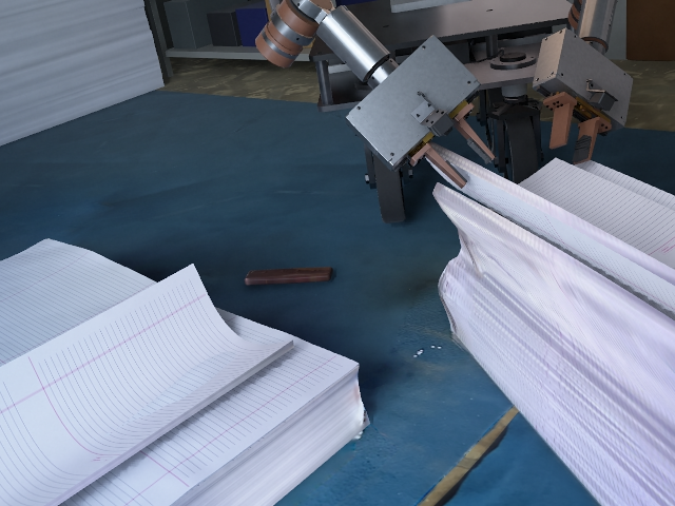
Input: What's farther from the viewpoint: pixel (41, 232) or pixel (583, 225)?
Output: Pixel (41, 232)
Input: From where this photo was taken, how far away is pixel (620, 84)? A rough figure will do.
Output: 1.1 meters
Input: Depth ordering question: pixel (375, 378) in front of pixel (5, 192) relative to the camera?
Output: Yes
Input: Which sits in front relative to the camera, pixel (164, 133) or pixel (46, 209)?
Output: Pixel (46, 209)
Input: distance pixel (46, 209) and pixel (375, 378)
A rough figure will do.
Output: 1.2 meters
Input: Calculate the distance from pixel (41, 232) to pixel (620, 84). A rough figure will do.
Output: 1.4 meters
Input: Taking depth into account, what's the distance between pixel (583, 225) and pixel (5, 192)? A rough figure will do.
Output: 1.9 meters
